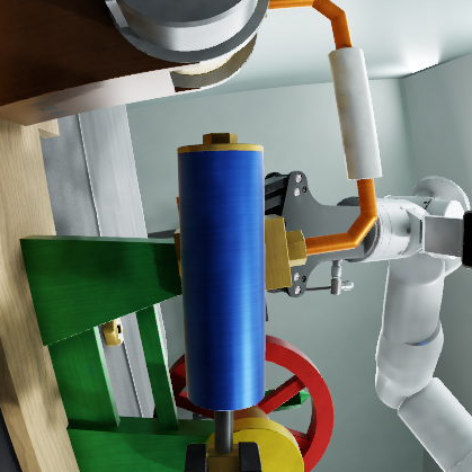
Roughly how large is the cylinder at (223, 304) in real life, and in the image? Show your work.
Actual span: about 9.0 cm
Opposite edges: (219, 132), (227, 411)
Span in the image = sqrt((227 - 219)^2 + (411 - 132)^2) = 279 px
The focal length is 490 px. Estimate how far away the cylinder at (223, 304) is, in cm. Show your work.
Depth = focal length * actual span / span in the image = 490 * 9.0 / 279 = 15.8 cm
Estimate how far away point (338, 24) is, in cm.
19.1
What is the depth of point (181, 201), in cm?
15.2
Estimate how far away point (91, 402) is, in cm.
23.2
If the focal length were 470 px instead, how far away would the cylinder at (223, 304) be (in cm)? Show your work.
Depth = focal length * actual span / span in the image = 470 * 9.0 / 279 = 15.2 cm
